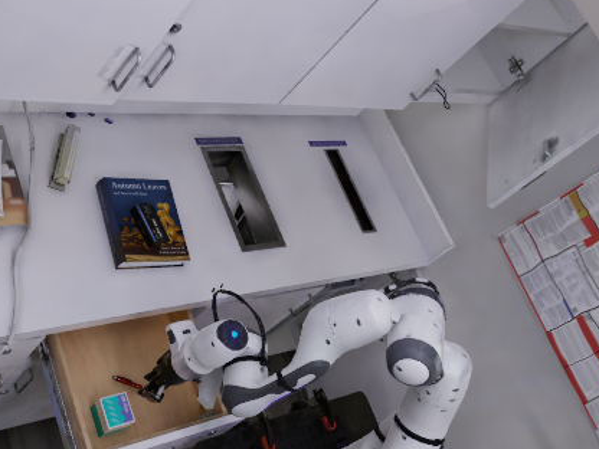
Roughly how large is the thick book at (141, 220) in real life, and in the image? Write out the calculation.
True size ≈ 23.9 cm
Edges: (131, 178), (153, 267)
Apparent size = √((153 − 131)² + (267 − 178)²) = 92 px
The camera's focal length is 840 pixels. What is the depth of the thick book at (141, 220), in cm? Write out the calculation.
Depth = focal length × true size ÷ apparent size = 840 × 23.9 ÷ 92 = 218.2 cm
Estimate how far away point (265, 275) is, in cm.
230.4
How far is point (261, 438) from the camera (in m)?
2.068
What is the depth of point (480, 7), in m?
1.950
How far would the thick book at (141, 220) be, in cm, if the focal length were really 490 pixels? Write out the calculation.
Depth = focal length × true size ÷ apparent size = 490 × 23.9 ÷ 92 = 127.3 cm
